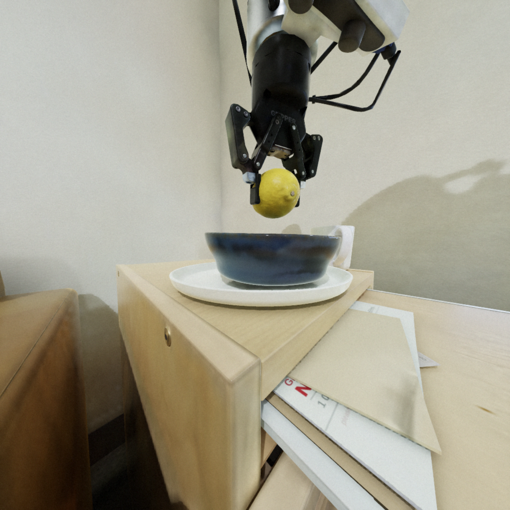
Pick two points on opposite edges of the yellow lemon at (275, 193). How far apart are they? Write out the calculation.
True size ~ 5.5 cm
Edges: (259, 188), (298, 200)
Size in pixels = sqrt((298 - 259)**2 + (200 - 188)**2) = 41 px
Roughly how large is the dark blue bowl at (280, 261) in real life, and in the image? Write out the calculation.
True size ~ 13.2 cm
Edges: (214, 258), (330, 261)
Size in pixels = sqrt((330 - 214)**2 + (261 - 258)**2) = 116 px
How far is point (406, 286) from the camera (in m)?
0.382
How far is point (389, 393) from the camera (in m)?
0.088
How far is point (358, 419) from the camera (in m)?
0.077
